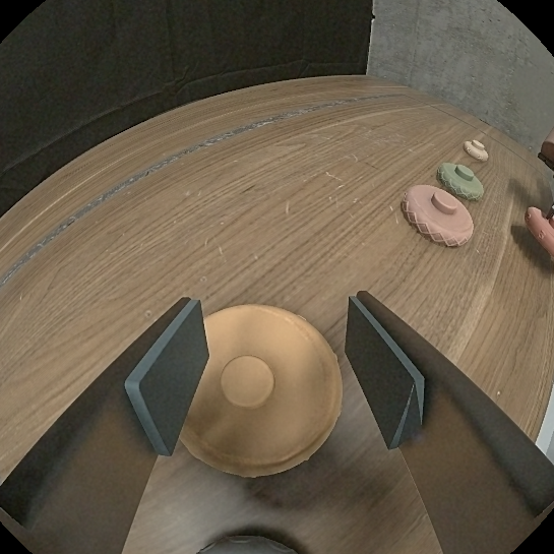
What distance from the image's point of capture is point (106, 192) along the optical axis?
9.69 inches

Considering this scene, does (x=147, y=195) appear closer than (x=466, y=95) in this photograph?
Yes

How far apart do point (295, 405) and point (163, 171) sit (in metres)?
0.283

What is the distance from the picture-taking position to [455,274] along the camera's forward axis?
0.165m

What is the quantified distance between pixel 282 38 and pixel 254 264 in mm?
687

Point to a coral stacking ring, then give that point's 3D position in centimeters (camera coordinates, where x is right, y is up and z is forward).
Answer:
[549,235], at (26.4, 4.3, 13.4)

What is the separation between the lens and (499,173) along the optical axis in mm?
285

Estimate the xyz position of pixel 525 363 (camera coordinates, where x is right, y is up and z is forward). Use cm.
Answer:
(19.4, -6.5, 11.6)

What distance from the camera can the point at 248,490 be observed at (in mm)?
92

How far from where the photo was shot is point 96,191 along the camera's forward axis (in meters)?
0.252

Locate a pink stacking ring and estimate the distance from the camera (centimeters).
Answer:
[422, 207], 18.4 centimeters

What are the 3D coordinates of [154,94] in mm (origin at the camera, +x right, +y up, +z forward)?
(-256, 390, 382)

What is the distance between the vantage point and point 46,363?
0.410ft

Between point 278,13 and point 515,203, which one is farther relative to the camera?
point 278,13

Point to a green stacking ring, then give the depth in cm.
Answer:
[455, 183], 21.8 cm

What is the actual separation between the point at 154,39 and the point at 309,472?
649 mm

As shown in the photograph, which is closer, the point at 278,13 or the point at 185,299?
the point at 185,299

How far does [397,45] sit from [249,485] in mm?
1177

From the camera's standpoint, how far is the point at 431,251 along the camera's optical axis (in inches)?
7.03

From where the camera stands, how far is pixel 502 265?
0.557 ft
